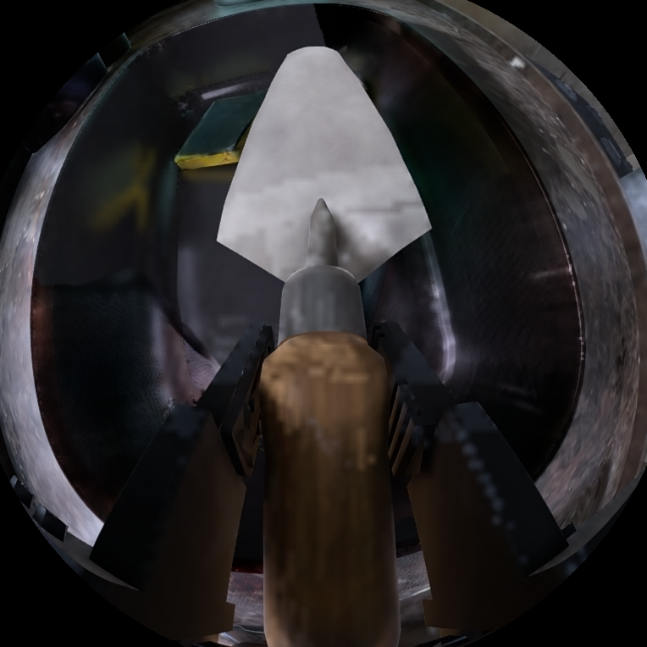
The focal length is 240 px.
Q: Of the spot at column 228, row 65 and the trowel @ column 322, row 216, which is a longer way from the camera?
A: The spot at column 228, row 65.
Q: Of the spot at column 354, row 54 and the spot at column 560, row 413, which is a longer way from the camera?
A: The spot at column 354, row 54.
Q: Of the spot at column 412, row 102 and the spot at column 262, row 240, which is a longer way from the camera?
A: The spot at column 412, row 102.
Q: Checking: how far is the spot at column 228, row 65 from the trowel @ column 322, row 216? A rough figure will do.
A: 0.31 meters.
